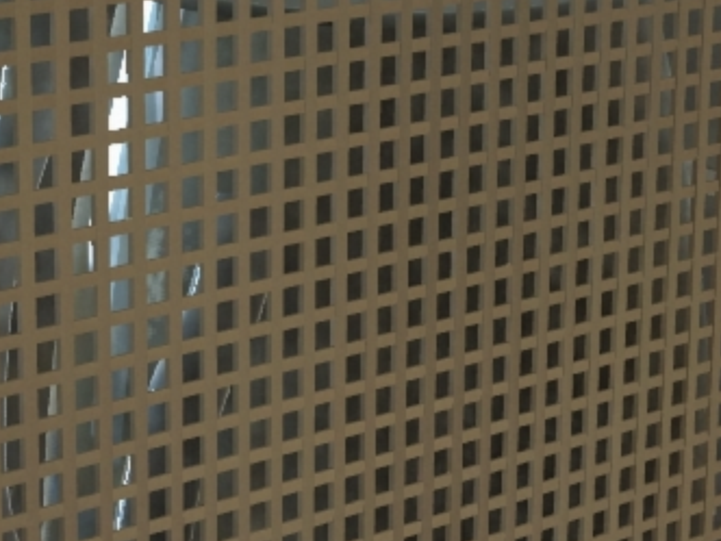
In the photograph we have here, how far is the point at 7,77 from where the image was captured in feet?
1.244

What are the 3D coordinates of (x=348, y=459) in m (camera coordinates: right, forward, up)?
(-0.001, 0.308, -0.022)

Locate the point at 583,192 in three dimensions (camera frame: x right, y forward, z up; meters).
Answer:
(0.026, 0.312, 0.009)

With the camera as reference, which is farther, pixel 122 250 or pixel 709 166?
pixel 709 166

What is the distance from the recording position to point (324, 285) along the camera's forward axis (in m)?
0.306

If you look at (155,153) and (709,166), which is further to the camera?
(709,166)

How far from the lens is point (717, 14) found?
0.399m

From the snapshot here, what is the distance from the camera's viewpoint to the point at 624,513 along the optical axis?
0.320 meters

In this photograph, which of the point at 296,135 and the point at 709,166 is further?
the point at 709,166

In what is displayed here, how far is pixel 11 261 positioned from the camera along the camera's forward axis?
0.365 meters

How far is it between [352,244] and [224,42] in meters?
0.028

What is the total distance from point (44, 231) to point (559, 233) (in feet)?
0.344

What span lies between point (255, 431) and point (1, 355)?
6.5 centimetres

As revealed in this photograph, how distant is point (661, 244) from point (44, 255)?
10.6 centimetres

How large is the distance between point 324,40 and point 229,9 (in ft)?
0.043

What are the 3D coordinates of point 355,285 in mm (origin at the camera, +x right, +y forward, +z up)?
(-1, 306, -2)

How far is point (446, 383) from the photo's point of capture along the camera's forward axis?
1.008 feet

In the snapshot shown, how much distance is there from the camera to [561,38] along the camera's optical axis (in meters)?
0.310

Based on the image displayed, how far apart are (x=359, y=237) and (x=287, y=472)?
2.8cm

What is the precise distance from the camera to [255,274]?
11.67 inches

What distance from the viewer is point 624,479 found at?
319 mm
